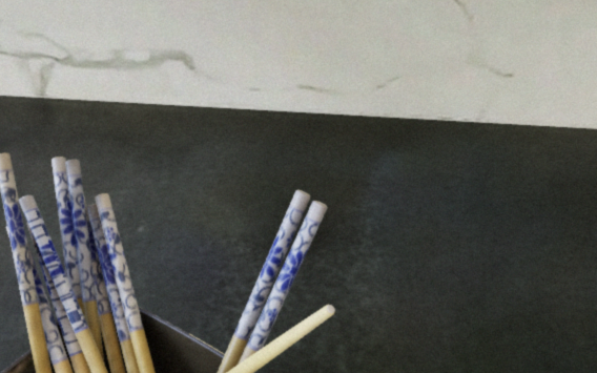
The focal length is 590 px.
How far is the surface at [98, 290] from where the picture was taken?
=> The surface at [98, 290] is at a depth of 295 mm.
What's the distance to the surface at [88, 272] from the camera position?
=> Along the camera's viewing axis, the surface at [88, 272] is 291 mm out.
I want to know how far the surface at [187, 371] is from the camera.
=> Relative to the camera, the surface at [187, 371] sits at a depth of 302 mm.
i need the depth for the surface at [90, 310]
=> Relative to the camera, the surface at [90, 310] sits at a depth of 289 mm.
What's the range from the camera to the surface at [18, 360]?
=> The estimated depth of the surface at [18, 360] from the camera is 272 mm.
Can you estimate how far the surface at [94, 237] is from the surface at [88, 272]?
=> From the surface at [88, 272] to the surface at [94, 237] it is 18 mm.
